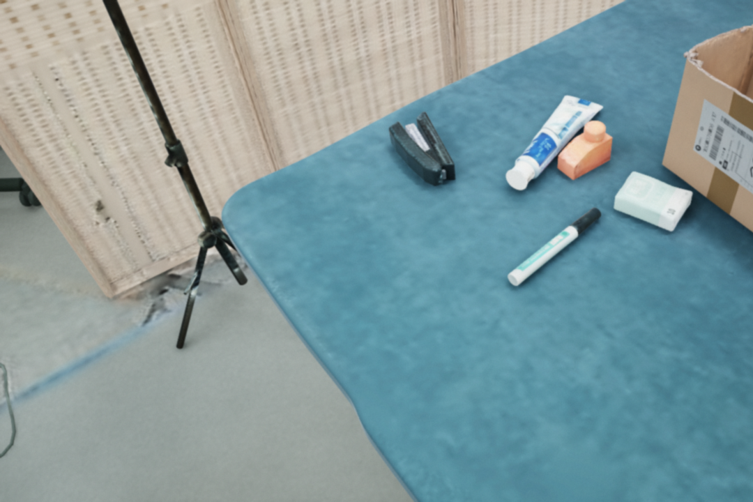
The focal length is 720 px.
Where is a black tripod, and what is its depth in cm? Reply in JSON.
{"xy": [122, 30], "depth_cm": 118.4}
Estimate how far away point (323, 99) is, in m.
1.74
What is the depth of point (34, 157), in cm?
147.0
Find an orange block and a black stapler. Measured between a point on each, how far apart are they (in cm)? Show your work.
Orange block: pixel (576, 163), depth ≈ 88.4 cm
Black stapler: pixel (406, 143), depth ≈ 92.7 cm
Offset in the image plane ≈ 21.5 cm
Depth offset = 92.7 - 88.4 = 4.3 cm
Straight-line distance = √(offset in the image plane² + depth offset²) = √(21.5² + 4.3²) = 21.9 cm
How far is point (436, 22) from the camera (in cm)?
173.8
